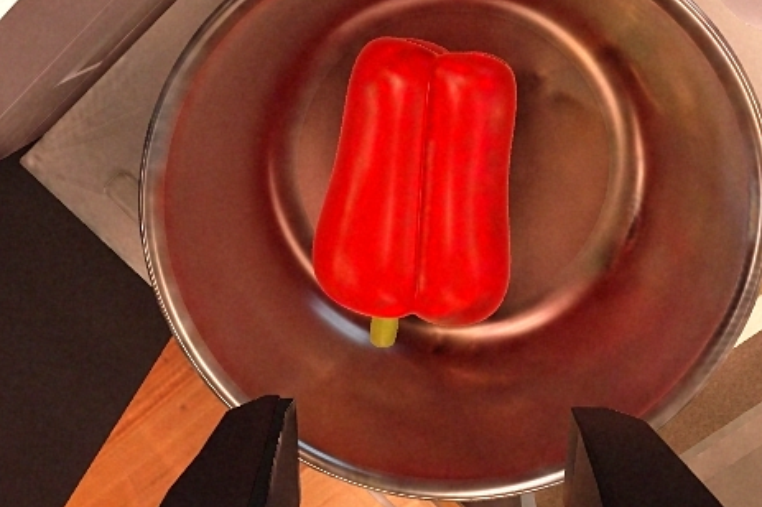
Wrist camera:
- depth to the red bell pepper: 7 in
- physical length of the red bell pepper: 2 in
